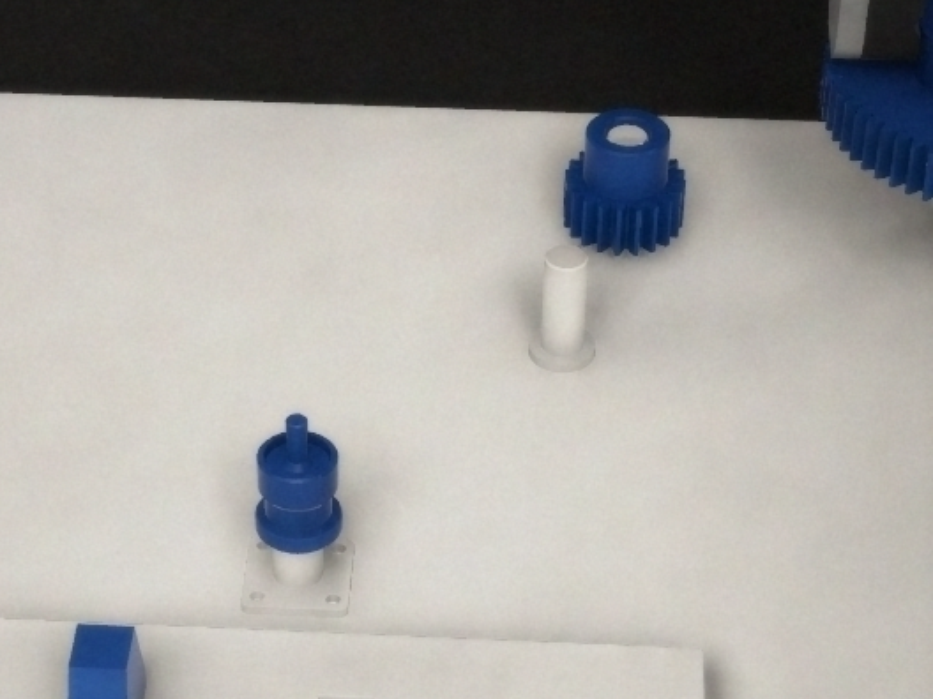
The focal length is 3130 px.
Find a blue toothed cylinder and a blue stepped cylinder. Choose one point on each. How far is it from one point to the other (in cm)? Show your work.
Blue toothed cylinder: pixel (651, 209), depth: about 57.4 cm
Blue stepped cylinder: pixel (292, 470), depth: about 49.7 cm
Difference across the image: about 8.1 cm
Depth difference = 57.4 - 49.7 = 7.7 cm
Distance = sqrt(difference across the image^2 + depth difference^2) = sqrt(8.1^2 + 7.7^2) = 11.2 cm
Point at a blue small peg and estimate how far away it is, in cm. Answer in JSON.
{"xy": [122, 683], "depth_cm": 46.2}
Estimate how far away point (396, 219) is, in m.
0.591
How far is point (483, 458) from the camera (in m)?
0.539
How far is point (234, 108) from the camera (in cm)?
62.0
